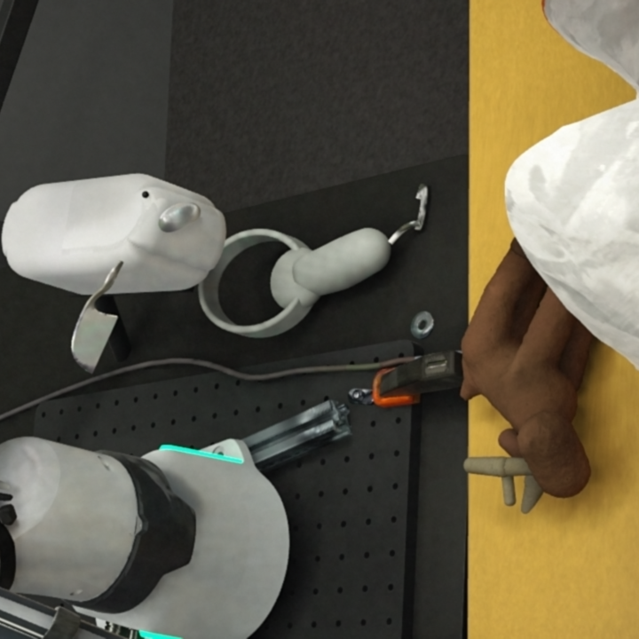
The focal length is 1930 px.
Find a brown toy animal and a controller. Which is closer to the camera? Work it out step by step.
Brown toy animal: pixel (542, 443), depth ≈ 123.9 cm
Controller: pixel (305, 282), depth ≈ 155.6 cm
Depths: 123.9 < 155.6
Closer: brown toy animal
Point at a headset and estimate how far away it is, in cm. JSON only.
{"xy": [53, 240], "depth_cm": 149.8}
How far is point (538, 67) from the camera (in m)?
1.413
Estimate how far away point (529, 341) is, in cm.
128.2
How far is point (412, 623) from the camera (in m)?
1.434
